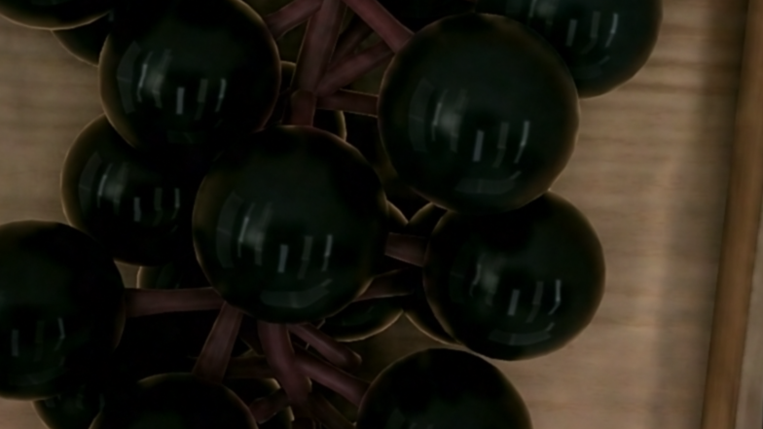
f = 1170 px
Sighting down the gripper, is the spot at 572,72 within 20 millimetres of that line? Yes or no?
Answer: No
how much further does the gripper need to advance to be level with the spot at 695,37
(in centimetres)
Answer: About 6 centimetres
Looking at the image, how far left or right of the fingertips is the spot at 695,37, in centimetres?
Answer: 5 centimetres right
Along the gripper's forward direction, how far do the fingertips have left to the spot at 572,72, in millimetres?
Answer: About 16 millimetres
